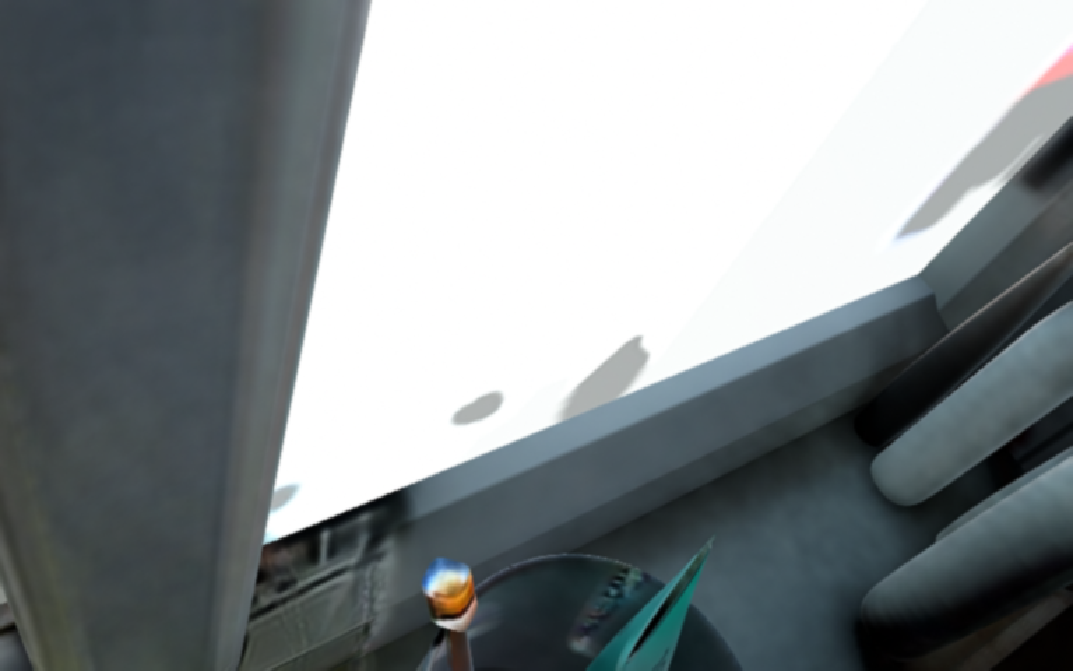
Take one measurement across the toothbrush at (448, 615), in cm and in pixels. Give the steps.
Actual size ~ 1.3 cm
Endpoints: (431, 619), (476, 609)
Apparent size = sqrt((476 - 431)**2 + (619 - 609)**2) = 46 px
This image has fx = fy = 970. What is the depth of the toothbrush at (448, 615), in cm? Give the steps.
Distance = focal length * actual size / apparent size = 970 * 1.3 / 46 = 27.4 cm
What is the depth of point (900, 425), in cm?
56.6
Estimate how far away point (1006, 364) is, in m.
0.475
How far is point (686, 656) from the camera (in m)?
0.353
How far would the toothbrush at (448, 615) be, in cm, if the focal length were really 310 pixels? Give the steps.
Distance = focal length * actual size / apparent size = 310 * 1.3 / 46 = 8.8 cm
